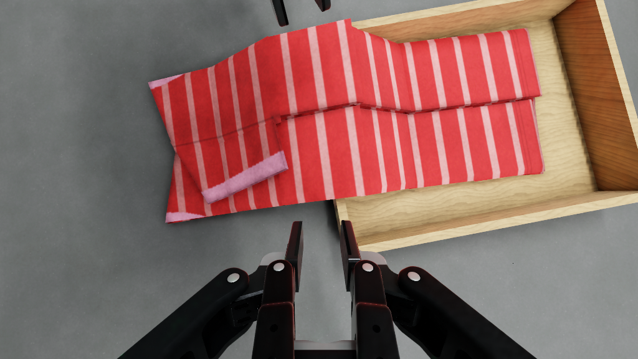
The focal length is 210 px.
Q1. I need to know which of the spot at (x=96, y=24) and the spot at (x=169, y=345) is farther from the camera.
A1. the spot at (x=96, y=24)

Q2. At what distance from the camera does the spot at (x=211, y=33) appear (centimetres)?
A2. 24.0 cm

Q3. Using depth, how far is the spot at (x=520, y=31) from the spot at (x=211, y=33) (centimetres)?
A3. 33.7 cm

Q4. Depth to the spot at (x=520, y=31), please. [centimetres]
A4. 22.8 cm

